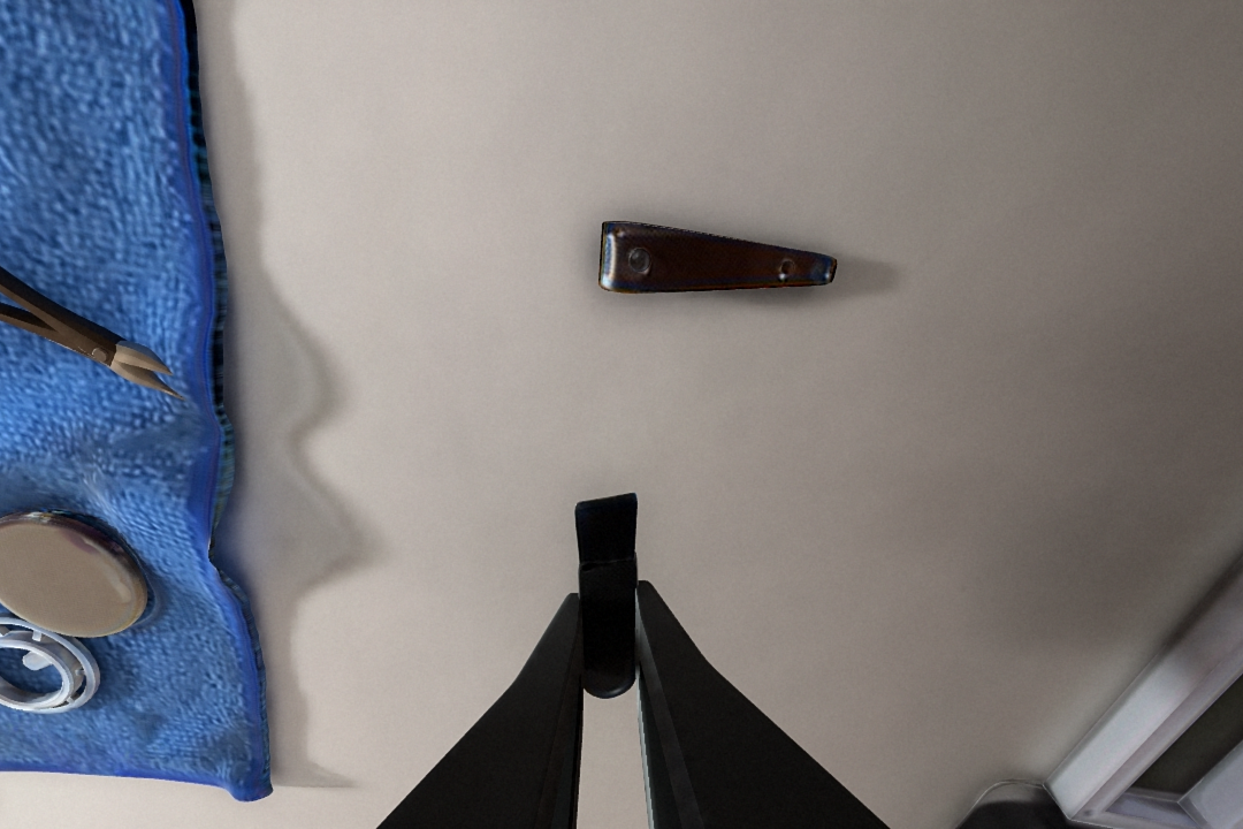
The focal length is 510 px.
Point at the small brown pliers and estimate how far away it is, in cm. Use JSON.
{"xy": [69, 324], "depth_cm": 10.8}
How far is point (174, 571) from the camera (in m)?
0.137
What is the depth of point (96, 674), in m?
0.152
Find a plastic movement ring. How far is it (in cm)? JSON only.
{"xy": [58, 648], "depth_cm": 14.8}
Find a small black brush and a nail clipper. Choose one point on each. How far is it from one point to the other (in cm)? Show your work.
Small black brush: pixel (595, 518), depth ≈ 9.4 cm
Nail clipper: pixel (760, 266), depth ≈ 10.8 cm
Difference in the image plane ≈ 6.1 cm
Depth difference = 10.8 − 9.4 = 1.4 cm
Straight-line distance = √(difference in the image plane² + depth difference²) = √(6.1² + 1.4²) = 6.3 cm
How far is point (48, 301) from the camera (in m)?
0.108
